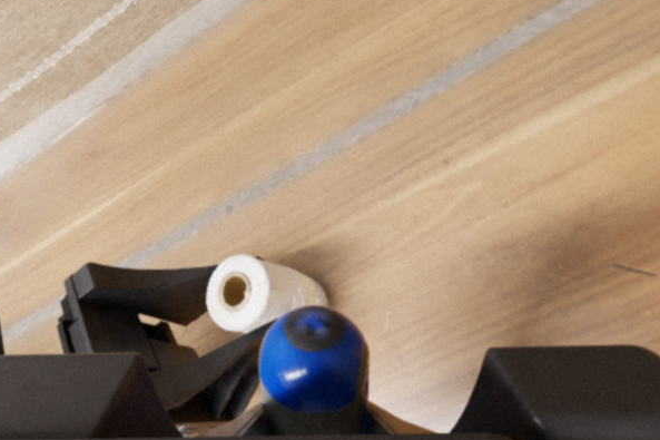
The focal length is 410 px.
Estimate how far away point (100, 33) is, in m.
0.518
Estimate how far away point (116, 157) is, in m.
0.551
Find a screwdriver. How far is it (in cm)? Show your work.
Pixel: (298, 400)
Edges: (259, 370), (369, 370)
Apparent size = 369 − 259 = 110 px
Actual size ≈ 3.2 cm
Depth = focal length × actual size ÷ apparent size = 410 × 3.2 ÷ 110 = 11.9 cm
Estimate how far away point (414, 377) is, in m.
0.289
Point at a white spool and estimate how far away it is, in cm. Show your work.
Pixel: (266, 293)
Edges: (252, 256), (272, 320)
Apparent size = √((272 − 252)² + (320 − 256)²) = 67 px
Actual size ≈ 4.3 cm
Depth = focal length × actual size ÷ apparent size = 410 × 4.3 ÷ 67 = 26.3 cm
